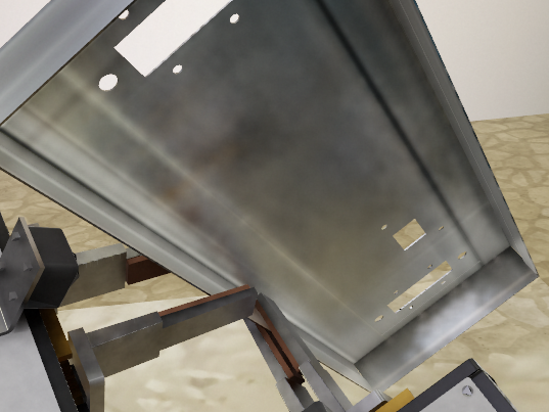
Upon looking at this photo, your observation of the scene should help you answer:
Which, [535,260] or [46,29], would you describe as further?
[535,260]

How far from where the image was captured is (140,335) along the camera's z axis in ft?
0.98

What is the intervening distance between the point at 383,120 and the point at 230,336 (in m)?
1.17

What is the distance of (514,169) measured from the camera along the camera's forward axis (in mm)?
2235

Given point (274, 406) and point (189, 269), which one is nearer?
point (189, 269)

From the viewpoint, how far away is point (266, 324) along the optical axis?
1.229 ft

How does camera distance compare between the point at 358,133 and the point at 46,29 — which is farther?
the point at 358,133

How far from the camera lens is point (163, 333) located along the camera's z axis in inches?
12.08

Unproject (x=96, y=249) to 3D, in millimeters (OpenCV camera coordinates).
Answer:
(-79, 20, 321)

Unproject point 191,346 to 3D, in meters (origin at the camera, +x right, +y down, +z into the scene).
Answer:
(-0.163, 0.276, 1.438)

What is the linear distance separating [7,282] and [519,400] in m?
1.14

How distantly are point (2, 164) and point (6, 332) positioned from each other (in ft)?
0.27

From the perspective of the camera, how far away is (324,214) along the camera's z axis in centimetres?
37.4

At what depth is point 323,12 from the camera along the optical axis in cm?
27.9

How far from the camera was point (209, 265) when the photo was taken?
14.03 inches

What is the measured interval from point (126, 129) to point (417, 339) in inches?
12.41

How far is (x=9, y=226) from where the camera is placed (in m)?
2.03
